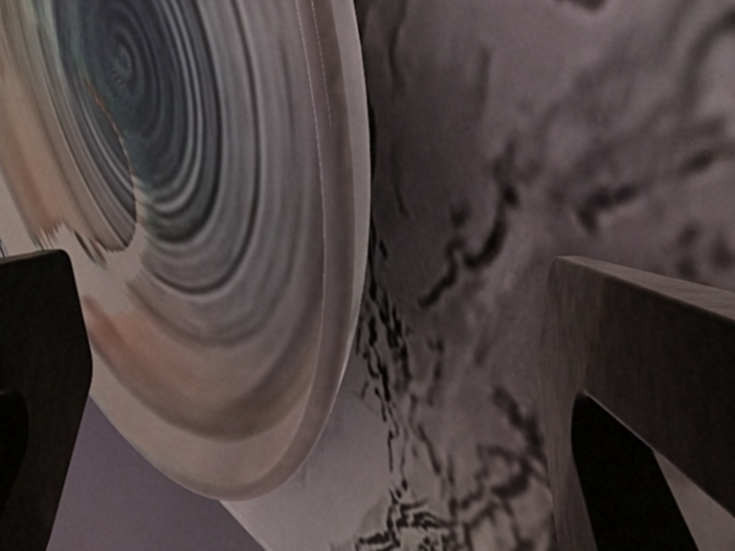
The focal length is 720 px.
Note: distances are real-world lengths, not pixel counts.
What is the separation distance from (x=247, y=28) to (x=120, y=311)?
11.8 centimetres

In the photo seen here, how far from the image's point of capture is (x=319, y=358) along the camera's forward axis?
0.336 feet

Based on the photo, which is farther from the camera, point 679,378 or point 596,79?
point 596,79

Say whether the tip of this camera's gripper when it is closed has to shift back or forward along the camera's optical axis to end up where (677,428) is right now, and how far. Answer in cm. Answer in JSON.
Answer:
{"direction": "back", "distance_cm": 3.0}

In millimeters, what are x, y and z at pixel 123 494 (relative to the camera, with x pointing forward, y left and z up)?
(311, 105, -94)

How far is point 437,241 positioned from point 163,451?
0.10 metres

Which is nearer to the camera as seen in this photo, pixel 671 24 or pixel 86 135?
pixel 671 24

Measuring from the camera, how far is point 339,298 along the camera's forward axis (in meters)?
0.10

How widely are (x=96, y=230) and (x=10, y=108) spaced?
5.0 centimetres

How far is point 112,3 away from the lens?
0.16 metres

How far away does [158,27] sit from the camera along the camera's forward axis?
144 mm

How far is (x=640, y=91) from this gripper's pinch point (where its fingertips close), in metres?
0.04

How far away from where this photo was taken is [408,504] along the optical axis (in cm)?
14.9

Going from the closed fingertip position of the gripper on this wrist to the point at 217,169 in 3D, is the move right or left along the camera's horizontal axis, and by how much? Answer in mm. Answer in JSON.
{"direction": "left", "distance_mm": 25}

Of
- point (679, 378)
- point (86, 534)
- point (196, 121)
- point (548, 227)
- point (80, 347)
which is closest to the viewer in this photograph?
point (679, 378)

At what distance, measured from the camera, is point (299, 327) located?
5.41 inches

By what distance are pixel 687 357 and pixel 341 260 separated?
5.6 cm

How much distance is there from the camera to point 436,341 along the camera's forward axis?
124 mm

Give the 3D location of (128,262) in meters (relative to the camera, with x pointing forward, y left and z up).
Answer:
(0.201, 0.066, 0.004)

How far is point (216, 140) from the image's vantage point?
0.14 meters

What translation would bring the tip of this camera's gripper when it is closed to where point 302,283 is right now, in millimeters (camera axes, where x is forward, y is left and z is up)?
(61, 6, 2)

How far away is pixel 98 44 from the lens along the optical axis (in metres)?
0.17

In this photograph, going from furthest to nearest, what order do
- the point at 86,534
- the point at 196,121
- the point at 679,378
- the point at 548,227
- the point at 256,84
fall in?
the point at 86,534
the point at 196,121
the point at 256,84
the point at 548,227
the point at 679,378

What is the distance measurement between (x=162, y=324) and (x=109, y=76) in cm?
6.6

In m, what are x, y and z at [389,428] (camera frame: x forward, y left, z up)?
(0.144, -0.004, -0.031)

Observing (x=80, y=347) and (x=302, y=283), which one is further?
(x=302, y=283)

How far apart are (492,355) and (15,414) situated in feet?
0.24
